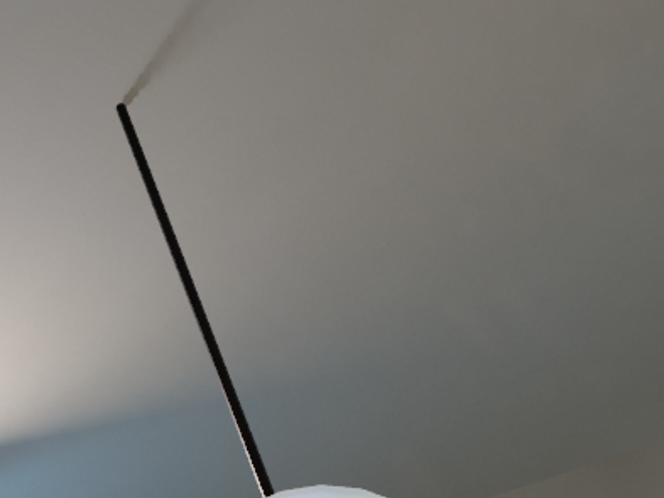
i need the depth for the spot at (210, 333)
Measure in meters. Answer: Approximately 2.11m.
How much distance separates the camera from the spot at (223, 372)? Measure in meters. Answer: Approximately 2.07m.
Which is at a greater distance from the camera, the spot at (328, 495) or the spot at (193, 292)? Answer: The spot at (193, 292).
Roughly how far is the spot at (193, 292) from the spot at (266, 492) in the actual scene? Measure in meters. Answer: Approximately 0.34m.
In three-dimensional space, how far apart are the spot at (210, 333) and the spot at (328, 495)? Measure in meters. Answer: Approximately 1.95m.
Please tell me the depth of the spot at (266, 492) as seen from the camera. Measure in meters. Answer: Approximately 1.95m.
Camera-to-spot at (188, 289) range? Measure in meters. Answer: Approximately 2.16m.
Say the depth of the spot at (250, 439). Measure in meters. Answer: Approximately 2.00m.
